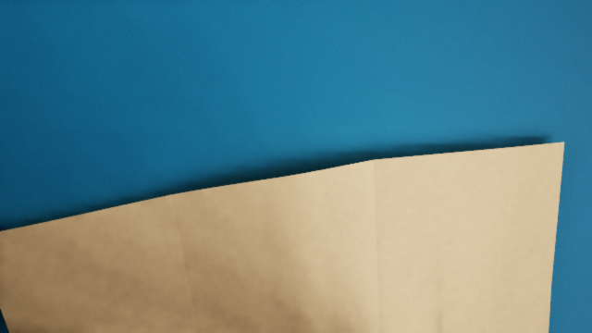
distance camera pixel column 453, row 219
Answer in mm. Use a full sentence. The scene depth at pixel column 453, row 219 is 97 mm.
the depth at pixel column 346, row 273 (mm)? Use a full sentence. In this image, the depth of pixel column 346, row 273 is roughly 98 mm.
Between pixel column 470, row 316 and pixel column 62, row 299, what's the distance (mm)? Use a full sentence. Measured in 3D, the distance from pixel column 470, row 316 to pixel column 62, row 299 is 74 mm.
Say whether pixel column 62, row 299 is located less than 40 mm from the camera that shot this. no
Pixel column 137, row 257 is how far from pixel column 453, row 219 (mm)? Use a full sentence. The vector from pixel column 453, row 219 to pixel column 137, row 257 has a length of 55 mm.
